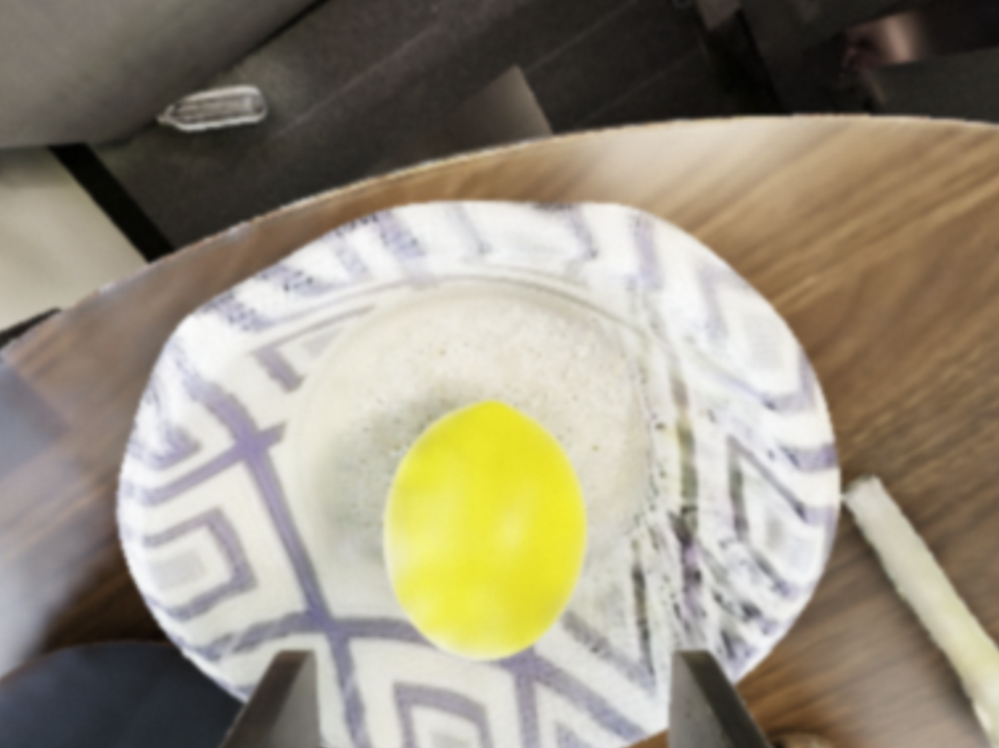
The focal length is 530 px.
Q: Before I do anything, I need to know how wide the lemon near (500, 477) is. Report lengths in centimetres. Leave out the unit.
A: 4.2
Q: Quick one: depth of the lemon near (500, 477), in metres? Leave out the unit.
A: 0.101
